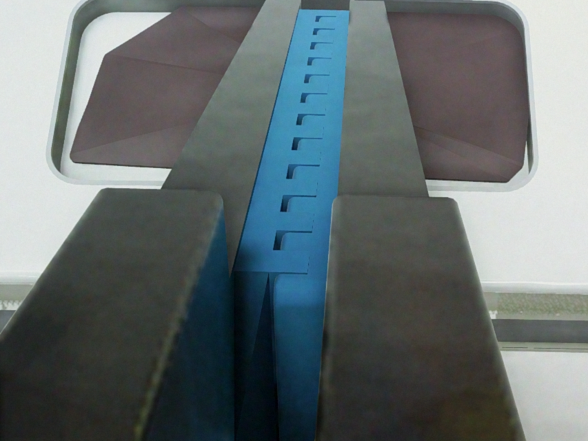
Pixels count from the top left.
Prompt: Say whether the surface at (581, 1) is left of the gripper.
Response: no

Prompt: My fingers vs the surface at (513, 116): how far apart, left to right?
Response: right 23 mm

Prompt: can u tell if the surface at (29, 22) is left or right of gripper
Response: left

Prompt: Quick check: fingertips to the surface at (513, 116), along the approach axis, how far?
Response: 7 mm

